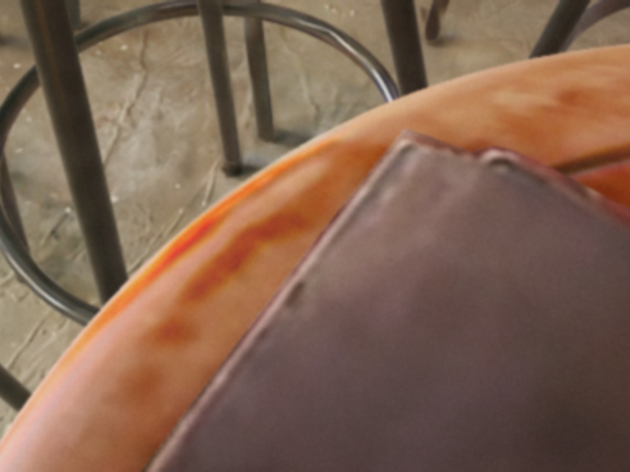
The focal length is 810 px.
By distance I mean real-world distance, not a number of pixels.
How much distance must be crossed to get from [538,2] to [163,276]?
50.22 inches

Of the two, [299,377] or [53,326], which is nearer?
[299,377]

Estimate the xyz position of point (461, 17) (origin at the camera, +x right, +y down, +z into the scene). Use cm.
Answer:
(23.5, -35.0, 128.5)

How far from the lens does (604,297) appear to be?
14.0cm

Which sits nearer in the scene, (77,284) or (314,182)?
(314,182)

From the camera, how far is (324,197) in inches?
6.29

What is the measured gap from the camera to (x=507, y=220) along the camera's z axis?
0.482ft

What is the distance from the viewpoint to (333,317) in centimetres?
13.9

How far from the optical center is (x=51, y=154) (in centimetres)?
113.6

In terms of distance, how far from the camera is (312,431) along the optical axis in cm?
12.6

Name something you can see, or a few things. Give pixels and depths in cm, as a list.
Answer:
- wooden stool (66, 68): 44.4 cm

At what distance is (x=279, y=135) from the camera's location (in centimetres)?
115.4

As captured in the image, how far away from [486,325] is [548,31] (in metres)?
0.654

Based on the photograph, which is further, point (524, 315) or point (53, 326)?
point (53, 326)

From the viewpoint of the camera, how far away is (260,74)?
3.476 ft

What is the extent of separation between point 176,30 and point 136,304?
1184 millimetres

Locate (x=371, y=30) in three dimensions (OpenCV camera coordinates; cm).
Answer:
(8.9, -32.5, 127.0)

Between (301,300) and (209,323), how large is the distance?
17 millimetres
